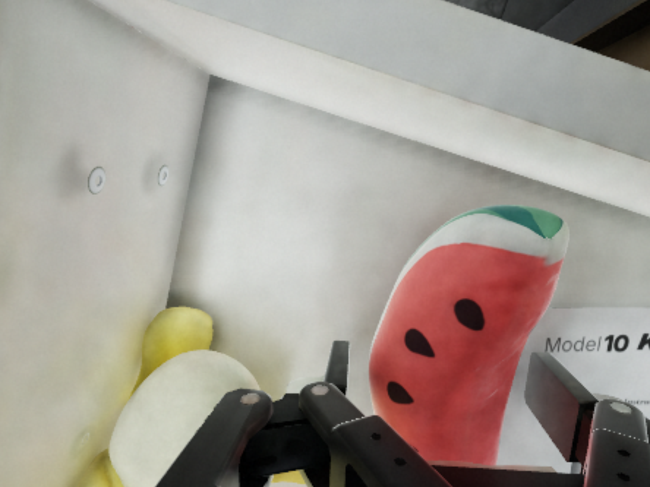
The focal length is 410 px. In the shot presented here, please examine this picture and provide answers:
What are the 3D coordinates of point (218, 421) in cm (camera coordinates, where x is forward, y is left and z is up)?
(9.8, 2.5, -4.4)

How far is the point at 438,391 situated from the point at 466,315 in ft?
0.09

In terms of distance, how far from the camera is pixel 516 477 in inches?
3.26

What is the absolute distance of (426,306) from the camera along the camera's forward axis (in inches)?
4.60

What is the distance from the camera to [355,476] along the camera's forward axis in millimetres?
88

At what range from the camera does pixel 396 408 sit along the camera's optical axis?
0.440 ft

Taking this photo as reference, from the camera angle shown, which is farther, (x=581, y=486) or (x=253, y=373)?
(x=253, y=373)

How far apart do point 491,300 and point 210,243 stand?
0.12 meters

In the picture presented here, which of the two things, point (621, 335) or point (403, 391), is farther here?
point (621, 335)

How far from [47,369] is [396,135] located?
0.14 m

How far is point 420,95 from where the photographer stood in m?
0.08

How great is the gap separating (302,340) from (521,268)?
4.17 inches

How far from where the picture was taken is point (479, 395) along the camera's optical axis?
0.414 feet

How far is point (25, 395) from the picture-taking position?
0.354 ft

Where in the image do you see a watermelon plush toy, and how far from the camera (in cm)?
(434, 394), 12.4 cm

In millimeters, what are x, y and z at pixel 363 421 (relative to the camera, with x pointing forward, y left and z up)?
(90, -9, -42)

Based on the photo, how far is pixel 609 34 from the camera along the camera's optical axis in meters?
0.32

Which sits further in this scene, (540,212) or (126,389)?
(126,389)
